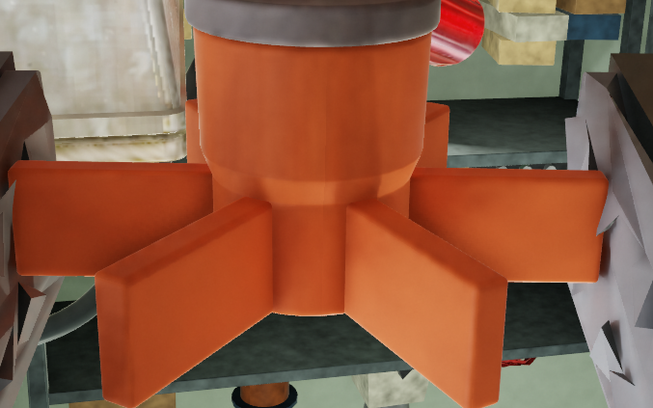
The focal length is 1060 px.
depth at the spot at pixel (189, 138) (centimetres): 7
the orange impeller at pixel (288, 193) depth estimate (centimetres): 5
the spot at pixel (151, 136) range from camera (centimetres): 22
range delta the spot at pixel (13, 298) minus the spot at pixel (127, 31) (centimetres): -15
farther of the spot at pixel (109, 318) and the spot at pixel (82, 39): spot at pixel (82, 39)
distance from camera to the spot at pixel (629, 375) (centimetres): 6
